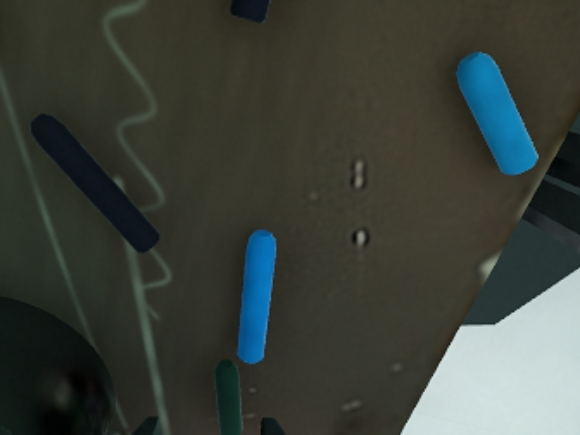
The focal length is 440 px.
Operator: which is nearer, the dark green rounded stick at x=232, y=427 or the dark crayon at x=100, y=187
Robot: The dark crayon.
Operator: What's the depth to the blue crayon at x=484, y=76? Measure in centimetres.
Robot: Around 8.0cm.
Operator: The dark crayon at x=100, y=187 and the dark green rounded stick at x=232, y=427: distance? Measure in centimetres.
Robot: Around 7.2cm.
